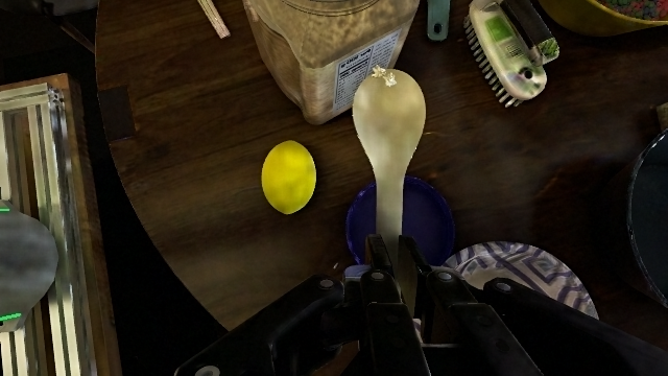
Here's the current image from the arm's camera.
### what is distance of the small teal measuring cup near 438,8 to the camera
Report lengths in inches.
13.2 in.

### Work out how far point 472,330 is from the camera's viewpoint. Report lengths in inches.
3.5 in.

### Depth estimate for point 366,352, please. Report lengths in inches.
3.5 in.

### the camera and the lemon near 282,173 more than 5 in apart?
Yes.

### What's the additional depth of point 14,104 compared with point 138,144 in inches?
8.4 in.

